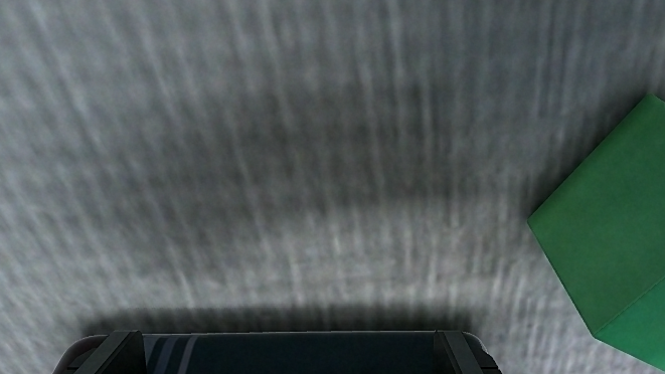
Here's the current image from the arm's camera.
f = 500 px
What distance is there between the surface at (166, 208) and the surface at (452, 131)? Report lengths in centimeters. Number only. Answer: 9.2
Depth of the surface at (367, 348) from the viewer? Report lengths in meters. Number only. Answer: 0.174
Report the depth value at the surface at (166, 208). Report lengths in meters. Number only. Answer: 0.161
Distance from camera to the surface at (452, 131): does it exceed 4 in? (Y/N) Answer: Y.
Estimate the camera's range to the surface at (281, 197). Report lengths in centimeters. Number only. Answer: 16.0
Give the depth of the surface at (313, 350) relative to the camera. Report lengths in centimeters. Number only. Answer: 17.3
